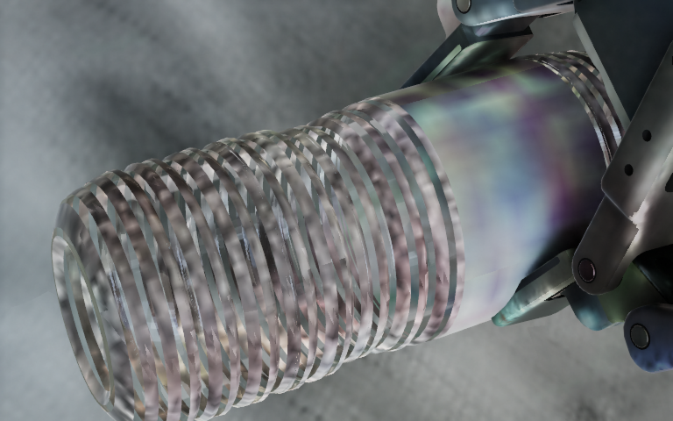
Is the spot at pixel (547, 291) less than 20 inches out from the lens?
yes
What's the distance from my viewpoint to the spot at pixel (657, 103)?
9.3 inches
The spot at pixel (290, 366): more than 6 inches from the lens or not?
yes
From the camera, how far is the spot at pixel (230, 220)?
10.2 inches
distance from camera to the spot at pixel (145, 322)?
10.0 inches
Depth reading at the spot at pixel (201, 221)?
10.2 inches
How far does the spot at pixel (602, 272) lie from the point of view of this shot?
10.3 inches
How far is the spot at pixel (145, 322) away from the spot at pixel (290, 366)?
1.5 inches
